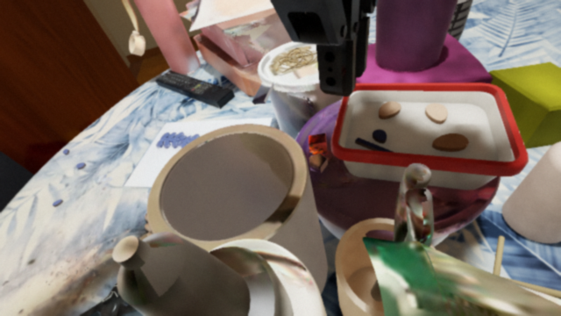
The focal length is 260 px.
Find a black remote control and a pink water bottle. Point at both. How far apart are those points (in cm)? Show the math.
Black remote control: pixel (210, 98), depth ≈ 48.6 cm
Pink water bottle: pixel (171, 33), depth ≈ 53.7 cm
Gap in the image plane ≈ 17.5 cm
Depth gap = 53.7 - 48.6 = 5.1 cm
Straight-line distance = √(gap in the image plane² + depth gap²) = √(17.5² + 5.1²) = 18.2 cm
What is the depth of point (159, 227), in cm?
14.2
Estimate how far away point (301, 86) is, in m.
0.29
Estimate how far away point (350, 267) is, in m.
0.23
